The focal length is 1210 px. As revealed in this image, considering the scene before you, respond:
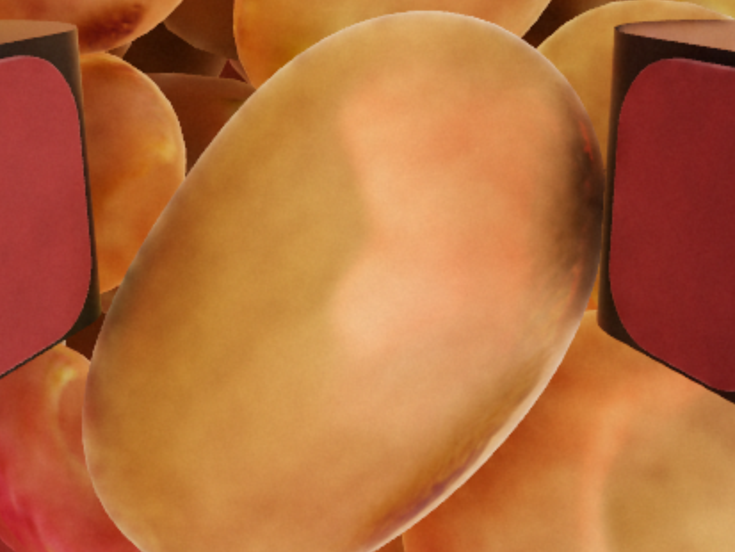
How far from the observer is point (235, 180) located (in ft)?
0.495

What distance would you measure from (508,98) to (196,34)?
0.120 meters

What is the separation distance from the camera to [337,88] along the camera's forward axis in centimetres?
15.1

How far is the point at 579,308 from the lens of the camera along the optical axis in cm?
15.7

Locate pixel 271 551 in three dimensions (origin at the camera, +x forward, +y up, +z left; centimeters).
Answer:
(15.3, -3.5, 1.2)

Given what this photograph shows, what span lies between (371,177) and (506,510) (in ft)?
0.201

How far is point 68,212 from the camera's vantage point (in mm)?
149

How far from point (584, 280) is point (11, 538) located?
0.361 ft

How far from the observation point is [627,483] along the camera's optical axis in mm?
173

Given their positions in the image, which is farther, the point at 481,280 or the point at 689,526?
the point at 689,526

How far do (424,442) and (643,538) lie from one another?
1.73 inches

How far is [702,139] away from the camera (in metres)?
0.130

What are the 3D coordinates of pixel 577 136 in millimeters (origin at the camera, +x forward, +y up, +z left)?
(155, 18, -27)

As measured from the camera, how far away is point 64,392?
20.5 centimetres

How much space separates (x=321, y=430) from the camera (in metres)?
0.146

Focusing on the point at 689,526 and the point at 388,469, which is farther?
the point at 689,526
